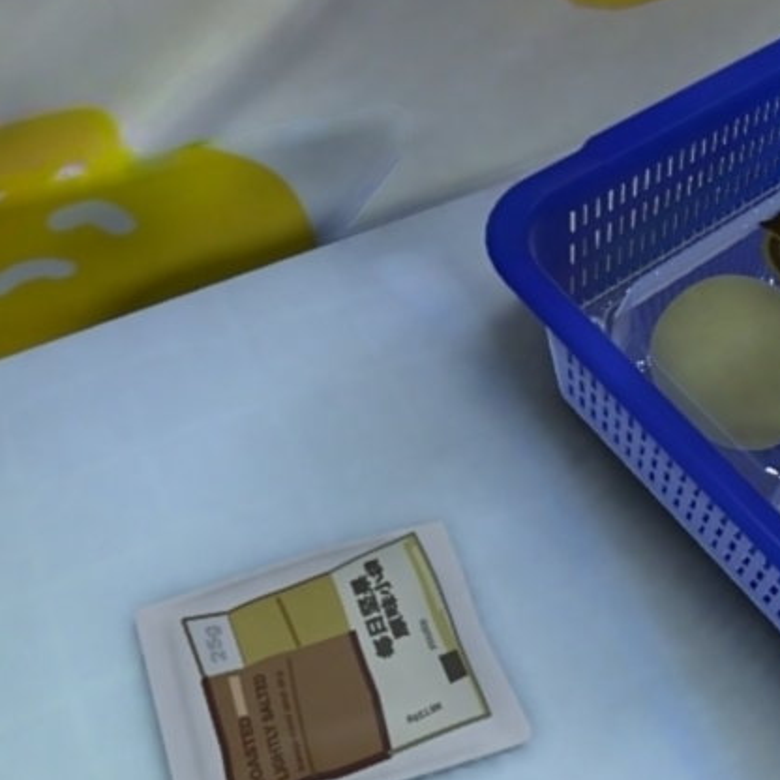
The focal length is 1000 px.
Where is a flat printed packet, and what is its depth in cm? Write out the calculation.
Pixel: (244, 689)
Opposite edges: (165, 744), (485, 635)
Span in the image = √((485 - 165)² + (744 - 635)²) = 338 px
Physical span ≈ 11.9 cm
Depth = focal length · physical span / span in the image = 1000 · 11.9 / 338 = 35.2 cm
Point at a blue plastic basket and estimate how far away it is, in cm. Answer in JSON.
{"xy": [522, 220], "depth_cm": 37.6}
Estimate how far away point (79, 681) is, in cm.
36.4
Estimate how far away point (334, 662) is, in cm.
36.1
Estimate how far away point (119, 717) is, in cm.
35.9
